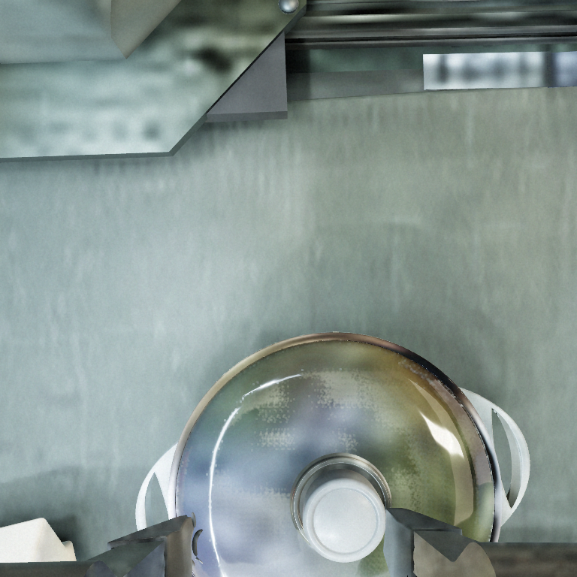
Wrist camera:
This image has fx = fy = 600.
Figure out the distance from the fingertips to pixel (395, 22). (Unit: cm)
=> 21
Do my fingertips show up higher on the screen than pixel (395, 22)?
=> no
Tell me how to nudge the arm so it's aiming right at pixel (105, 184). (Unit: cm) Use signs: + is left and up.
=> 9, 12
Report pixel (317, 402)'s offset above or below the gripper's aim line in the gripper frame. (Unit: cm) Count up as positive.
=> 3
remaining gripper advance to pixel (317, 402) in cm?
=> 4
